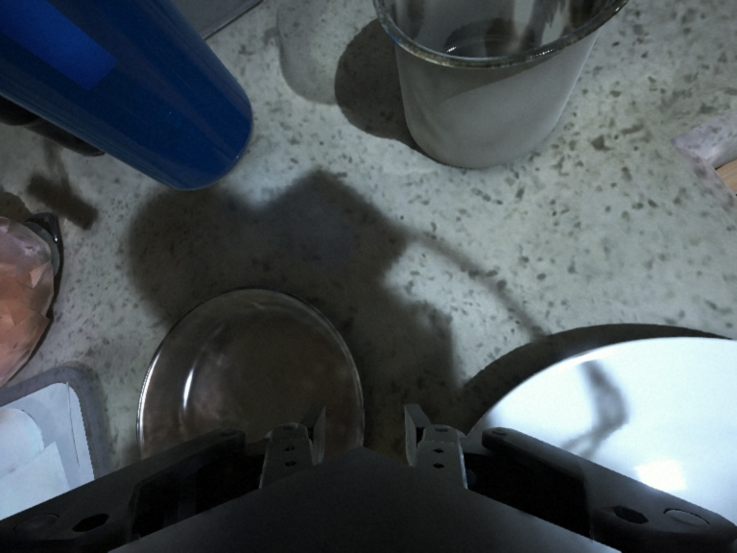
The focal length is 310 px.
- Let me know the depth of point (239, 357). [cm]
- 19.8 centimetres
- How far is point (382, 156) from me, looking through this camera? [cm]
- 20.4 centimetres
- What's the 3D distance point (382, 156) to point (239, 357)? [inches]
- 6.2 inches
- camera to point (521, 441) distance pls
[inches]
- 3.8 inches
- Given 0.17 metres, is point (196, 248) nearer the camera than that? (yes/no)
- No
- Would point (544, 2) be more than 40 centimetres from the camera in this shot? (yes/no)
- No
